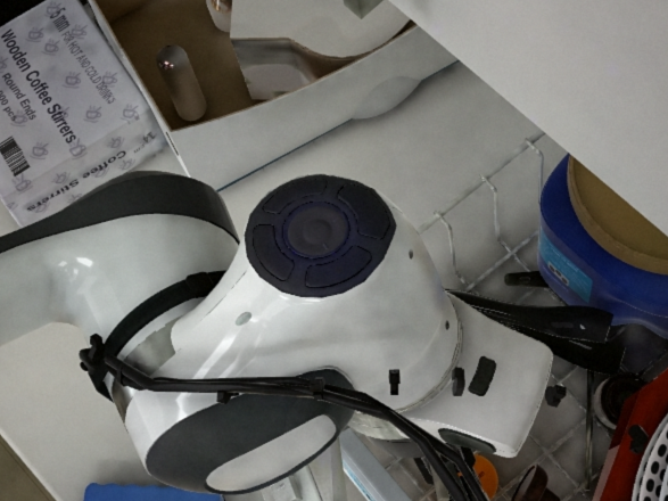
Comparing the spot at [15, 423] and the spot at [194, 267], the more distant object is the spot at [15, 423].
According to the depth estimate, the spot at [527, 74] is 64.5 centimeters from the camera.
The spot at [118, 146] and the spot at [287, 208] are 54.0 centimeters apart.
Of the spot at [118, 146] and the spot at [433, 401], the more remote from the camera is the spot at [118, 146].
